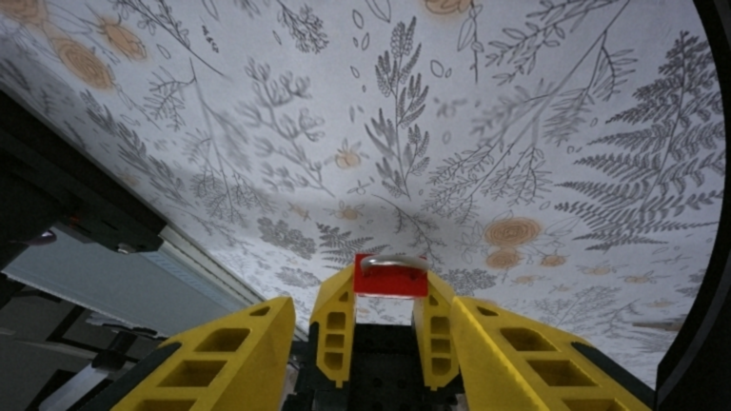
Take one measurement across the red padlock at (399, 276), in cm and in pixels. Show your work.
Actual size ~ 3.8 cm
Edges: (354, 274), (427, 278)
Apparent size = sqrt((427 - 354)**2 + (278 - 274)**2) = 73 px
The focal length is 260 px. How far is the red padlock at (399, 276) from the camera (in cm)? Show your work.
Distance = focal length * actual size / apparent size = 260 * 3.8 / 73 = 13.5 cm
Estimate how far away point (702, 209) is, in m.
0.164
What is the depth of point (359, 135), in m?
0.160
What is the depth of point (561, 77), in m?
0.120
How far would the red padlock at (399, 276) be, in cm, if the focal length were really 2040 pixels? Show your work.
Distance = focal length * actual size / apparent size = 2040 * 3.8 / 73 = 106.2 cm
